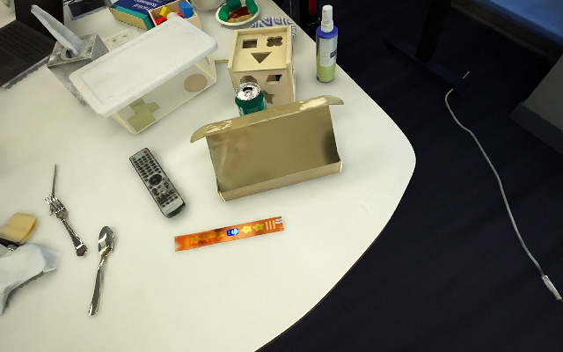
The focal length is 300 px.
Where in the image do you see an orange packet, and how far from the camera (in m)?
(233,234), 0.599 m

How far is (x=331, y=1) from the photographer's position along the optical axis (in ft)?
7.709

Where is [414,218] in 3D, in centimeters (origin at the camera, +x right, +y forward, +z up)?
(60.4, 135.8, -19.3)

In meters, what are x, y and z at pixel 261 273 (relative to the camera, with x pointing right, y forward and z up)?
(-0.037, 0.559, -0.181)

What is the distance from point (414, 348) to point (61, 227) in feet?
3.898

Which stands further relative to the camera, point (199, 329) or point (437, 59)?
point (437, 59)

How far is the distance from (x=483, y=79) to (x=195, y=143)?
1.788m

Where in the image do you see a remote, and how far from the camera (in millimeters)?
[154, 173], 679 millimeters

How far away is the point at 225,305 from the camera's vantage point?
0.535 meters

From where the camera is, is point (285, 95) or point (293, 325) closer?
point (293, 325)

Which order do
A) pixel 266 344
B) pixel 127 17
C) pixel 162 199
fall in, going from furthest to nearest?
pixel 127 17, pixel 162 199, pixel 266 344

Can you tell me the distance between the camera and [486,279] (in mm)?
1196

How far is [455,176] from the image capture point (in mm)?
1447

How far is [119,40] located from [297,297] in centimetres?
101.5

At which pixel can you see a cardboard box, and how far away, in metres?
(263, 154), 0.596 metres

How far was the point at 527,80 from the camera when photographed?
1716mm

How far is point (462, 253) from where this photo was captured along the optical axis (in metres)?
1.259

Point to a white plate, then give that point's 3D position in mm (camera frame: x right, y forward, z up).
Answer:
(247, 20), at (-109, 968, 501)

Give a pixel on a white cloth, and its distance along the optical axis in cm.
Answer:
(19, 266), 58.0 cm

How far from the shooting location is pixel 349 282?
4.086ft

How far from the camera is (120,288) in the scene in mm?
572

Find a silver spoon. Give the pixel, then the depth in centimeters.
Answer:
(104, 239), 62.2 centimeters

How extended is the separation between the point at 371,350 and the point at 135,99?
3.748 feet
